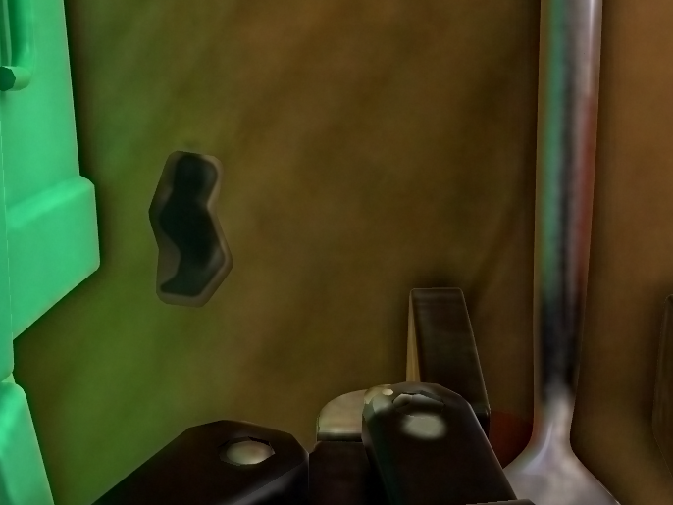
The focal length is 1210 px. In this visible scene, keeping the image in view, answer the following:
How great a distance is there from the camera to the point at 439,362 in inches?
5.60

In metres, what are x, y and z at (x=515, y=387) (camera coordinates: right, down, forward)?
(0.026, 0.020, 0.174)

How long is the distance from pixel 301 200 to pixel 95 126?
0.101ft

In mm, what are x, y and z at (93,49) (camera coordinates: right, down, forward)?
(-34, -28, 170)

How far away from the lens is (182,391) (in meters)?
0.18

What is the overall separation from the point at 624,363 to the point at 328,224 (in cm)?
4.7

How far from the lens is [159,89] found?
0.17 meters

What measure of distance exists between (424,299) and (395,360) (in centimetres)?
1.7

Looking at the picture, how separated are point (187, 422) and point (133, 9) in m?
0.06

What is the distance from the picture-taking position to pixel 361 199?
17.1 cm

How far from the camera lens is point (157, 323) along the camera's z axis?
0.574 ft

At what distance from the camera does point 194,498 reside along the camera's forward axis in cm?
10.9

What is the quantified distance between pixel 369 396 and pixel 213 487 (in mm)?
22

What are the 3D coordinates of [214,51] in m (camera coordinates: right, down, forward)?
(-0.017, -0.028, 0.169)

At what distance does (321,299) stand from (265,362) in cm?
1.2

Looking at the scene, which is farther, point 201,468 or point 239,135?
point 239,135

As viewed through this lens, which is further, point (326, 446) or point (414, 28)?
point (414, 28)

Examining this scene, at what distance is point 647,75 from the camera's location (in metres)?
0.17

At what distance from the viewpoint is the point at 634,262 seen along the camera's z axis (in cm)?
17.1

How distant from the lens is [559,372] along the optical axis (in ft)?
0.53

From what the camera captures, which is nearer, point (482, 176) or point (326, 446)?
point (326, 446)
